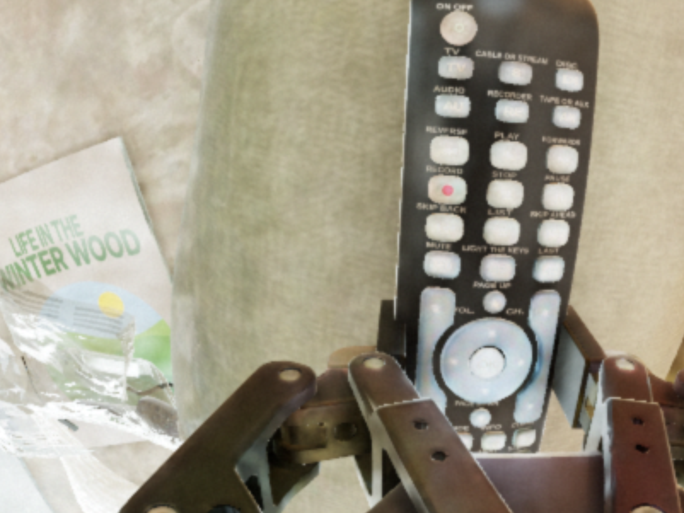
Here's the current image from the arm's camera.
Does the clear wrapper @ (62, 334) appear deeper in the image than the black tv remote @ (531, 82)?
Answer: yes
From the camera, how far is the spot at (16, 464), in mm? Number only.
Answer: 461
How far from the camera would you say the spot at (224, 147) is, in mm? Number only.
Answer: 228
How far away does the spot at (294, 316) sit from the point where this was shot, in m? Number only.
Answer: 0.23
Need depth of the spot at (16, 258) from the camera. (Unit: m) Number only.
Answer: 0.37
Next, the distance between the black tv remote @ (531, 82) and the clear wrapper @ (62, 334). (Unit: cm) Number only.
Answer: 32
